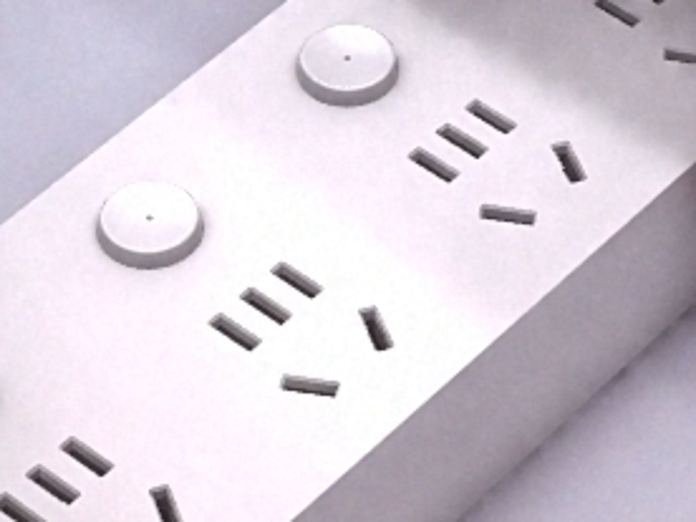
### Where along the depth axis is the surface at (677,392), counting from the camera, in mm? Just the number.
580

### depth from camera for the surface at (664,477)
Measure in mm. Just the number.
569

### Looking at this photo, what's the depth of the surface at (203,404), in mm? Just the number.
539

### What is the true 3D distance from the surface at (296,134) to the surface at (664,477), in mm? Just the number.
72

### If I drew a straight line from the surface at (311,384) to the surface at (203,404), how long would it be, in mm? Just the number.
15

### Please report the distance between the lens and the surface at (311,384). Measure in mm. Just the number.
543

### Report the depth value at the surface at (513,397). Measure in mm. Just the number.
558

